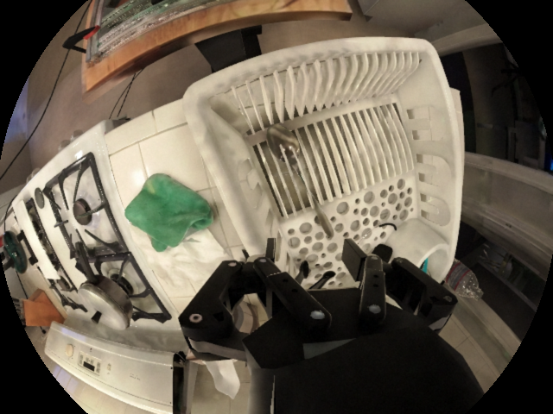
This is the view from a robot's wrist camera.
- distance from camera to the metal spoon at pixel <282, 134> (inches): 10.0
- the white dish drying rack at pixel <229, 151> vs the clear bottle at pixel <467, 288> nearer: white dish drying rack
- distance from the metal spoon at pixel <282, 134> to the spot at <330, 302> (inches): 8.9
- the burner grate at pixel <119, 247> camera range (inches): 12.4
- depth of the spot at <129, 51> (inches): 8.7
